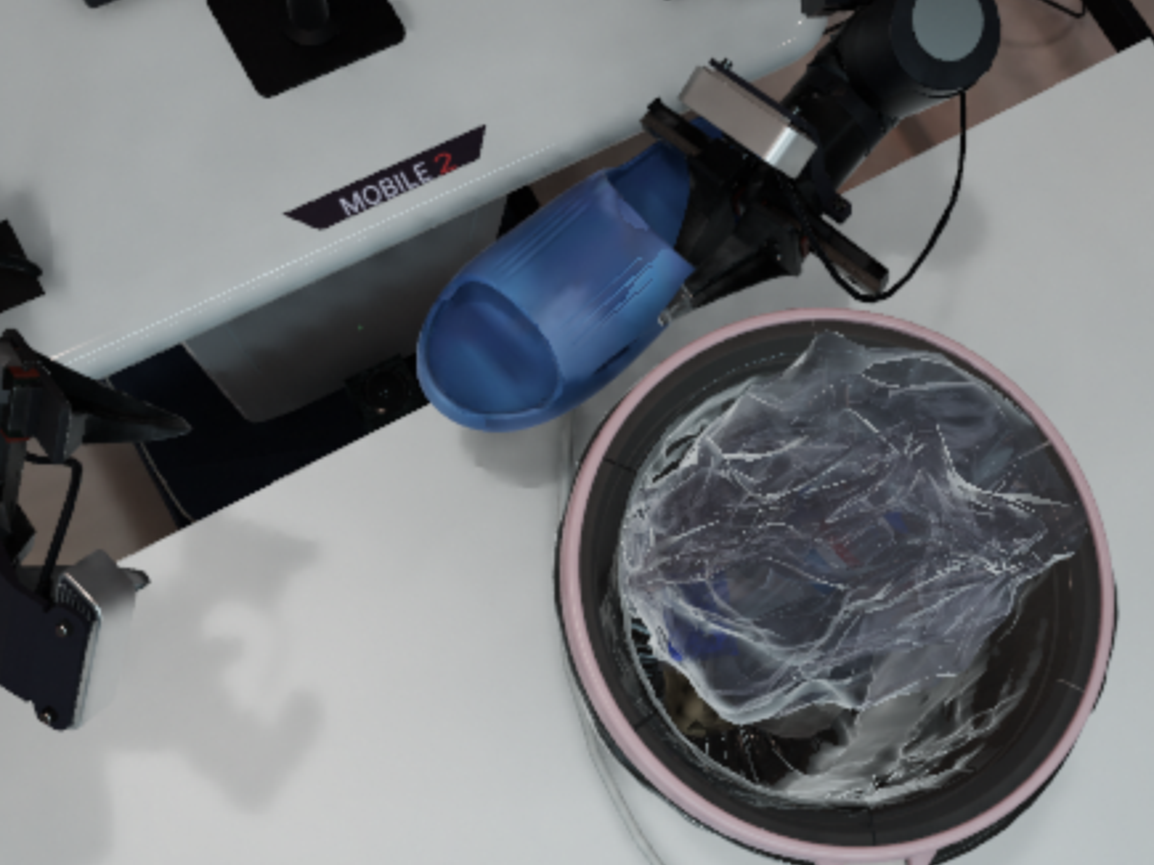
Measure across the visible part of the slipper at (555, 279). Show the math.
Actual size ≈ 9.8 cm
Edges: (516, 225), (621, 370)
Apparent size = √((621 − 516)² + (370 − 225)²) = 179 px
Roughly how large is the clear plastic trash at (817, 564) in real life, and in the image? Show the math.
Actual size ≈ 18.3 cm
Edges: (692, 681), (1000, 395)
Apparent size = √((1000 − 692)² + (681 − 395)²) = 420 px
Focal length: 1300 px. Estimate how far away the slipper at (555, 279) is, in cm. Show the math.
Depth = focal length × actual size ÷ apparent size = 1300 × 9.8 ÷ 179 = 71.2 cm
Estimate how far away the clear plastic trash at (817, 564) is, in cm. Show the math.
Depth = focal length × actual size ÷ apparent size = 1300 × 18.3 ÷ 420 = 56.6 cm
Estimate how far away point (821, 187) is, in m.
0.71
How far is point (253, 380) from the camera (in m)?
1.33
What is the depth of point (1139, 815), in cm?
84.8
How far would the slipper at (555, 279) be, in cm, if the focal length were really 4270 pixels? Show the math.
Depth = focal length × actual size ÷ apparent size = 4270 × 9.8 ÷ 179 = 233.8 cm
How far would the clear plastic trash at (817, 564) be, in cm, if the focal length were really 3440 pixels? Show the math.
Depth = focal length × actual size ÷ apparent size = 3440 × 18.3 ÷ 420 = 149.9 cm
